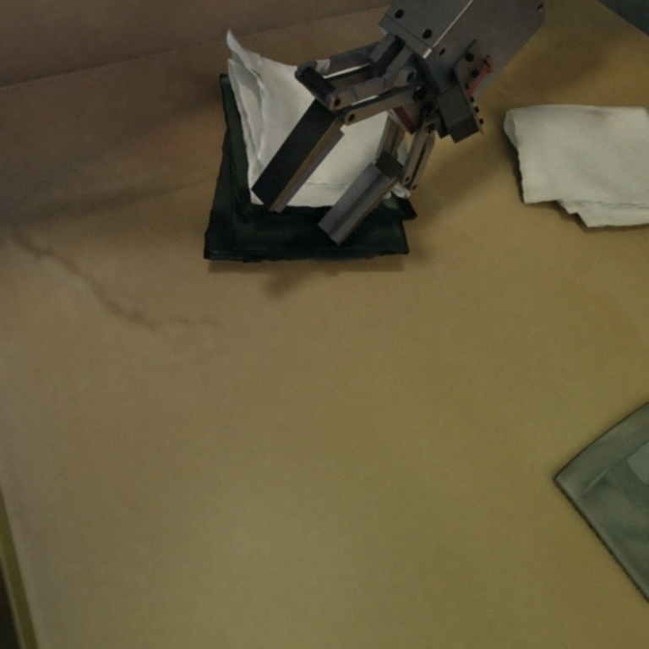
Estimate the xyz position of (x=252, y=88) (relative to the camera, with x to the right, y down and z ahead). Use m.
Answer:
(-0.059, -0.192, 0.404)

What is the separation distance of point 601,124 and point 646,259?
16.5cm

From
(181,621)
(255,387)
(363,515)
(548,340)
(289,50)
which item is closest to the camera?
(181,621)

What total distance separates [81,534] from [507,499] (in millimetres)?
282

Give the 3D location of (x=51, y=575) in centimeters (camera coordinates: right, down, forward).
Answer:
(-16.4, 15.1, 29.7)

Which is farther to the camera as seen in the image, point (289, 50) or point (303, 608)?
point (289, 50)

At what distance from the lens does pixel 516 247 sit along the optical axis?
1.545 ft

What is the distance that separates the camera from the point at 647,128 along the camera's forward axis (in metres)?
0.546

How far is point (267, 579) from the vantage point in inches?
12.07

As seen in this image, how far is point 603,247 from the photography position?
1.579 ft

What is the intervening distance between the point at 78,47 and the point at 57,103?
14.1 cm

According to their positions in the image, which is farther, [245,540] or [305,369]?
[305,369]

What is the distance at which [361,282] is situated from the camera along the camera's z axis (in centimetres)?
43.3

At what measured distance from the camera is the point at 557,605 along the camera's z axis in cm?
31.3

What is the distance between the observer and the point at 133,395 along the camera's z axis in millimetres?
361

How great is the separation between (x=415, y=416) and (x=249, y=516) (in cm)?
13.8

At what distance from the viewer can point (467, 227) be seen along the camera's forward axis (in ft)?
1.570

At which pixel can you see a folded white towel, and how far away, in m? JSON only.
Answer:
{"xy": [557, 161], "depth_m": 0.503}
